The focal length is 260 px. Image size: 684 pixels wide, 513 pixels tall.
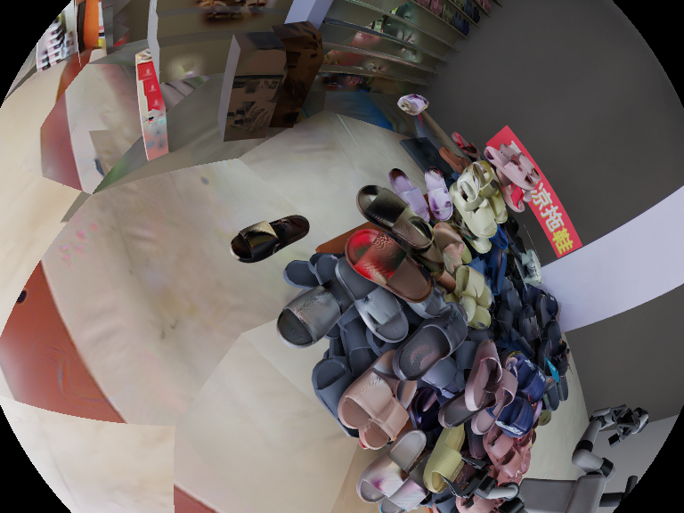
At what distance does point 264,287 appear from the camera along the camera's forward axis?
145.9 cm

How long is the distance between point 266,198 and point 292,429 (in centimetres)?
148.4

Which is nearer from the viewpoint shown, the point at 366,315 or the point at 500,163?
the point at 366,315

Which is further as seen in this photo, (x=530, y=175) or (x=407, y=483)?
(x=530, y=175)

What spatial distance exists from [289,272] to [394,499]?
0.715 m

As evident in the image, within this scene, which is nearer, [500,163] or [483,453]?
[483,453]

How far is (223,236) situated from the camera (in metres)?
1.463

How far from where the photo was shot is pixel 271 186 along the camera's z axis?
1.757m

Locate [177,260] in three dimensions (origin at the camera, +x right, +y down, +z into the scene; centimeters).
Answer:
(-95.2, 2.3, 127.9)

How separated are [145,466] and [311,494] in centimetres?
94.6

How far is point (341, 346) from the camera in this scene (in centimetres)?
67.9

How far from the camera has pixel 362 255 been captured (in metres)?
0.596

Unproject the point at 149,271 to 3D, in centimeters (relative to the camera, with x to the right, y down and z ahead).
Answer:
(-109.8, 8.4, 117.5)

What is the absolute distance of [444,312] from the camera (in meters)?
0.643

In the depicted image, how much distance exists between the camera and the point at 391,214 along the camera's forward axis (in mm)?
632

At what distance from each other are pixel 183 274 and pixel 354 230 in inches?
40.54

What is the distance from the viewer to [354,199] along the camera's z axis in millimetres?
2054

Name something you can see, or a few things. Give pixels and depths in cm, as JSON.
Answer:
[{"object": "yellow-green slippers", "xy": [447, 447], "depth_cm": 52.3}, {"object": "navy slippers", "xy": [534, 378], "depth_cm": 57.6}]
